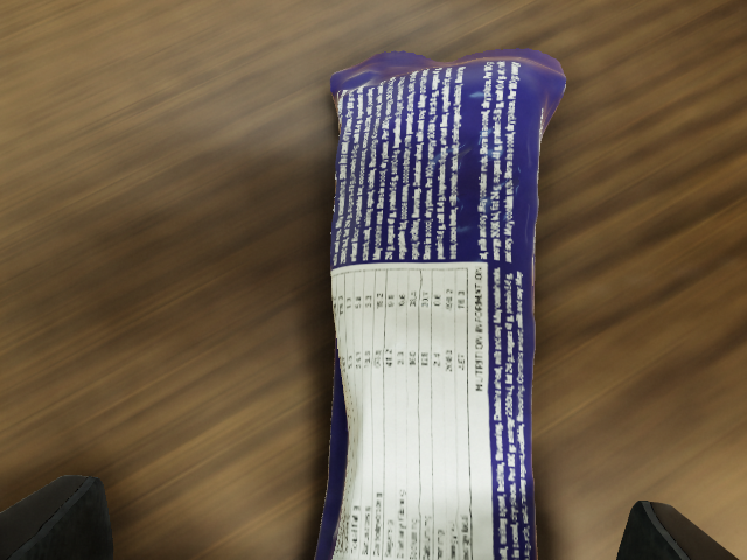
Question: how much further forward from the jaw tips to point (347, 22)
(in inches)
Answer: Around 3.3 in to go.

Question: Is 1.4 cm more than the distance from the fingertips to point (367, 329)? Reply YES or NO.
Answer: NO

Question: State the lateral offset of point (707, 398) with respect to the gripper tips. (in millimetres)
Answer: 51 mm right or so.

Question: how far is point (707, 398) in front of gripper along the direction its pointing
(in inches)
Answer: About 1.1 in.

